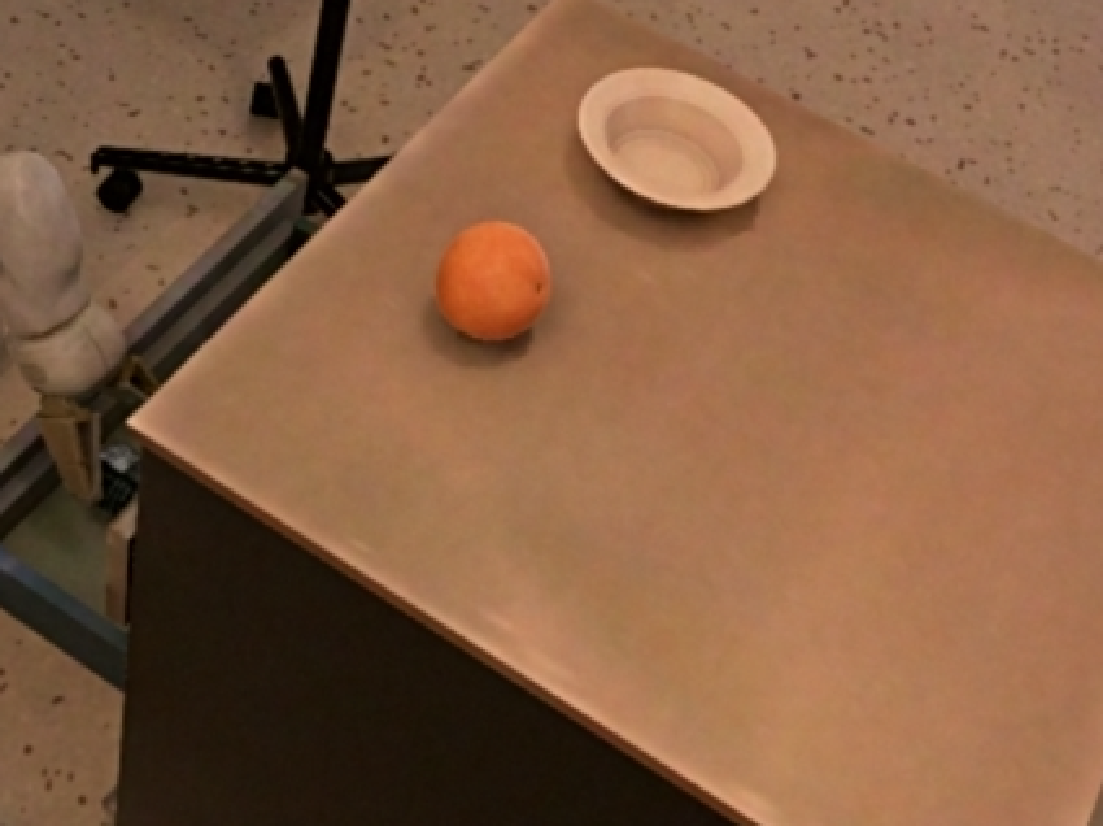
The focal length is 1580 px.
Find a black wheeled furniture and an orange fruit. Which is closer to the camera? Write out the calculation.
Black wheeled furniture: at (112, 190), depth ≈ 223.6 cm
Orange fruit: at (512, 281), depth ≈ 105.4 cm
Comparison: 105.4 < 223.6
Closer: orange fruit
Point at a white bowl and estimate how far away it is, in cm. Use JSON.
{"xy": [676, 125], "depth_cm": 125.8}
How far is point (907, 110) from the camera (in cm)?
267.1
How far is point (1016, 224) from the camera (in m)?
1.265
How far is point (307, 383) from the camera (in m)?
1.067
